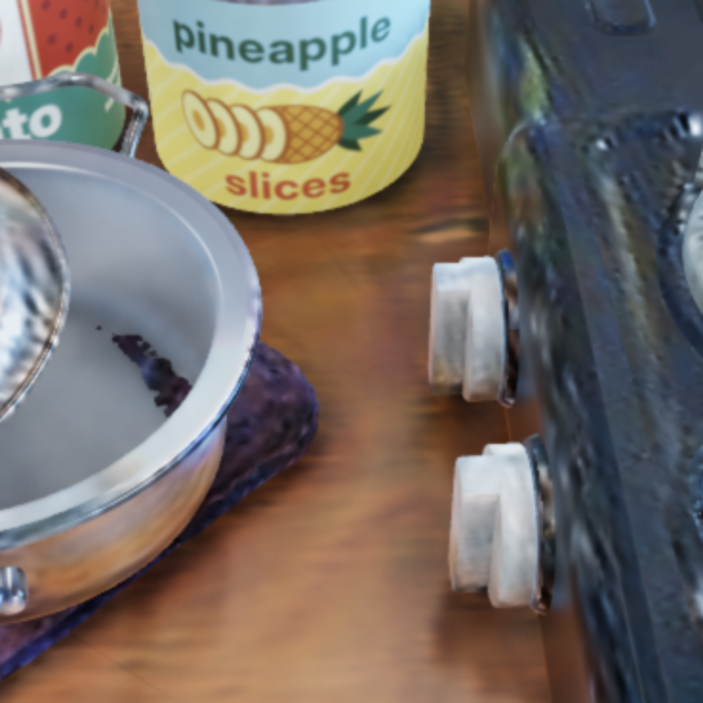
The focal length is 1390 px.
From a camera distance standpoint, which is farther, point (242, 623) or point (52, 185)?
point (52, 185)

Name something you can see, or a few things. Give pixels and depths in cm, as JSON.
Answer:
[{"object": "stove knob", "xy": [507, 530], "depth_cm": 22.4}, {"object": "silver pot", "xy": [60, 511], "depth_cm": 20.5}]

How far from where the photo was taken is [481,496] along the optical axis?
0.742ft

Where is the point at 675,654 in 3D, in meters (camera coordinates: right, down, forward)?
(0.044, 0.042, 0.189)

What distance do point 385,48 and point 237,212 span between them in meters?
0.052

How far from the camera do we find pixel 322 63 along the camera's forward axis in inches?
11.68

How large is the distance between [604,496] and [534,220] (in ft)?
0.221

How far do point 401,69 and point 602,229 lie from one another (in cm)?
7.9

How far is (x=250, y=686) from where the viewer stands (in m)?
0.235

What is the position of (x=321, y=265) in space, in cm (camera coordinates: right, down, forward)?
(-0.7, -1.9, 31.2)

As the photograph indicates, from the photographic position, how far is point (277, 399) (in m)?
0.269

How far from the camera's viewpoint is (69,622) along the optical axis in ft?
0.787

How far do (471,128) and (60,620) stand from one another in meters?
0.170

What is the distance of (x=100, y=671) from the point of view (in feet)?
0.777

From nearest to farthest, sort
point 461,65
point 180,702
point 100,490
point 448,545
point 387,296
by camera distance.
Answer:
point 100,490, point 180,702, point 448,545, point 387,296, point 461,65

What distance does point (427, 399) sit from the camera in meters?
0.283

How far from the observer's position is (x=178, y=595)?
24.8cm
